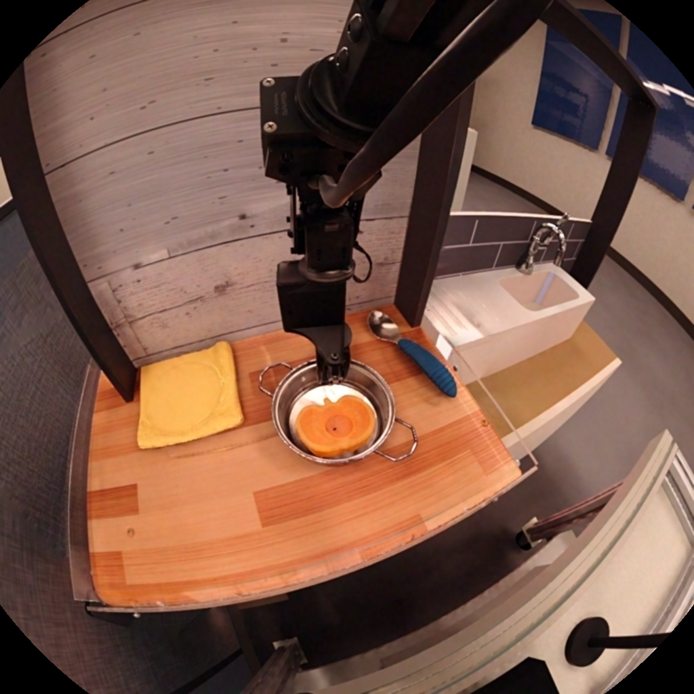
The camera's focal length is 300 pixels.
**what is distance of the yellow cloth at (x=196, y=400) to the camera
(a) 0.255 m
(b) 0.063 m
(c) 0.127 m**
(a) 0.255 m

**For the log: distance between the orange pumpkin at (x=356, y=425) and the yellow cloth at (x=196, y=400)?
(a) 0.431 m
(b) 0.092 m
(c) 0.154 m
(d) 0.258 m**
(c) 0.154 m

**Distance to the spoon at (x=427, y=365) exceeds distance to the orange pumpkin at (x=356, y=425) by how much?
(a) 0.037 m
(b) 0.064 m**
(b) 0.064 m

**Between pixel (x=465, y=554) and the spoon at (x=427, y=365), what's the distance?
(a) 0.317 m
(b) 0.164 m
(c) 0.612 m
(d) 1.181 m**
(c) 0.612 m

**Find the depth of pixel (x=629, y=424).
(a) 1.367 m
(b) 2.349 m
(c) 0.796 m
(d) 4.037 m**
(c) 0.796 m

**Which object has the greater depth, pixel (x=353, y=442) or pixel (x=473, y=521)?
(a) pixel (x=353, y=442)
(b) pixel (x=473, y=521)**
(b) pixel (x=473, y=521)

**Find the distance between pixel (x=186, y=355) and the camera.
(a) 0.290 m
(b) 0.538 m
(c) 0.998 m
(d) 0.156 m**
(a) 0.290 m

